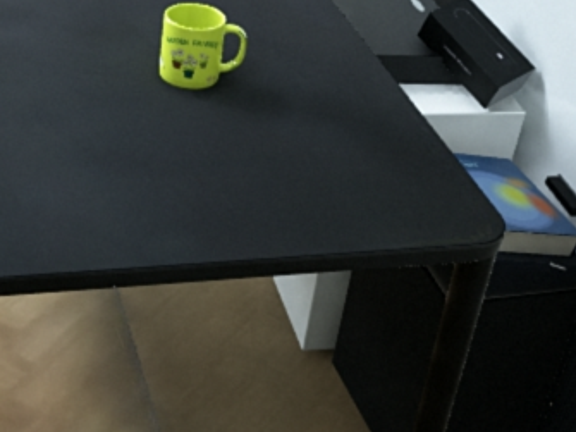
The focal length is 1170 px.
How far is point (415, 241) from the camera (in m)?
1.399
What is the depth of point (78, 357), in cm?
226.4
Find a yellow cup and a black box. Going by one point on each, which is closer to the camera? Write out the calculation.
Yellow cup: pixel (198, 47), depth ≈ 161.8 cm
Black box: pixel (485, 45), depth ≈ 209.4 cm
Depths: 161.8 < 209.4
Closer: yellow cup
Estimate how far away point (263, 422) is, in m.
2.166
